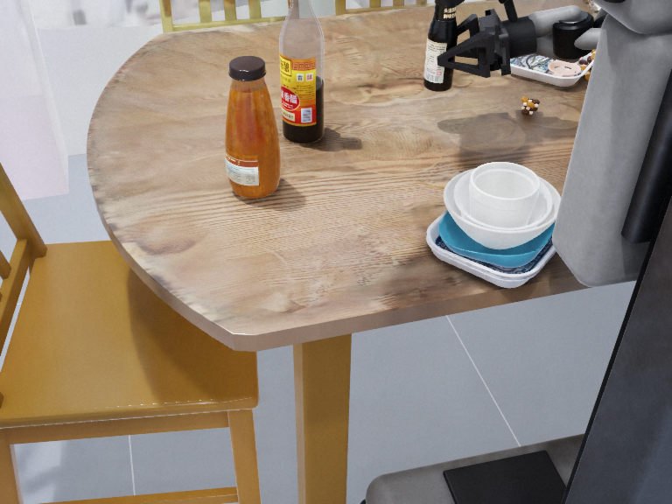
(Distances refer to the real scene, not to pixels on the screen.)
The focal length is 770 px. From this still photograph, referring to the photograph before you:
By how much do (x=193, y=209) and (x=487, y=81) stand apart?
23.75 inches

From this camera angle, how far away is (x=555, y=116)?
4.135ft

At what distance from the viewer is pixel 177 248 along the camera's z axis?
0.98m

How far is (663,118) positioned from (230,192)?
59.5 centimetres

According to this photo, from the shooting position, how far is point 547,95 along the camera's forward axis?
1.32 metres

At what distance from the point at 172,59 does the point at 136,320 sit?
486 millimetres

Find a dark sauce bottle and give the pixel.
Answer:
(447, 31)

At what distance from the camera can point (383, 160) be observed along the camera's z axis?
115.2cm

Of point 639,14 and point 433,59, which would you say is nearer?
point 639,14

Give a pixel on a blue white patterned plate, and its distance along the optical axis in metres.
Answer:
(457, 262), 0.931 metres

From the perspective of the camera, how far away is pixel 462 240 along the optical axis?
38.63 inches

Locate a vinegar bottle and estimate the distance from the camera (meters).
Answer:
[309,39], 1.080 meters

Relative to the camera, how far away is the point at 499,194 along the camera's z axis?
3.224ft

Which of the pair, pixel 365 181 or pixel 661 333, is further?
pixel 365 181

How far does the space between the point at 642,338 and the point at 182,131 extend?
0.75m

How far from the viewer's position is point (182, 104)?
128.0 centimetres

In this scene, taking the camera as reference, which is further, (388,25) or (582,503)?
(388,25)

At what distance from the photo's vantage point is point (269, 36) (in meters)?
1.50

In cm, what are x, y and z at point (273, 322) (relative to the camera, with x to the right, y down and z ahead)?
(-7.2, 8.1, 88.2)

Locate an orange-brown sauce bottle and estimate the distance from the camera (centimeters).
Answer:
(252, 173), 103.6 centimeters

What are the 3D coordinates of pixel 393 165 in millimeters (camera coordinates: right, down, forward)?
(85, -128, 1141)
